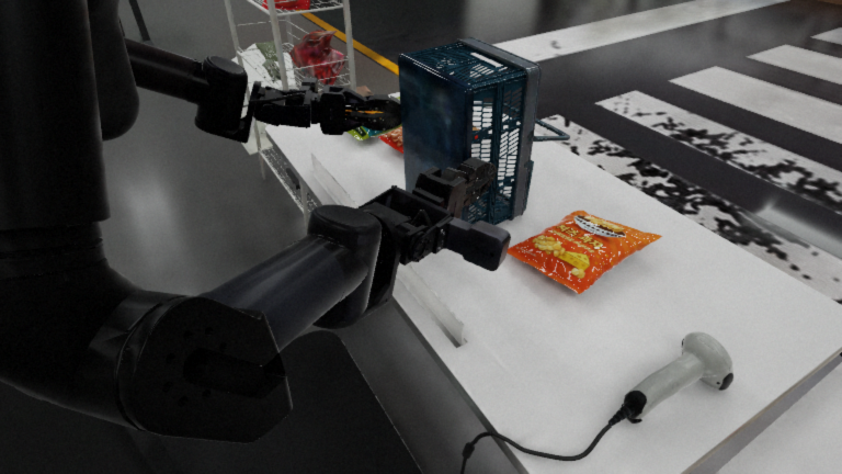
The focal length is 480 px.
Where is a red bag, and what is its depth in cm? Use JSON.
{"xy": [300, 56], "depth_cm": 188.4}
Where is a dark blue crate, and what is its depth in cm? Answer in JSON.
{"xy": [430, 104], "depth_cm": 81.8}
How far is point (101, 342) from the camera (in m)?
0.252
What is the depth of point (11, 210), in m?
0.220
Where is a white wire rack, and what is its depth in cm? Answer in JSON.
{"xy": [348, 33], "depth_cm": 169.1}
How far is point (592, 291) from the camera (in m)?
0.805
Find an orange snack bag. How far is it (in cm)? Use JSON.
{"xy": [588, 238], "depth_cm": 83.1}
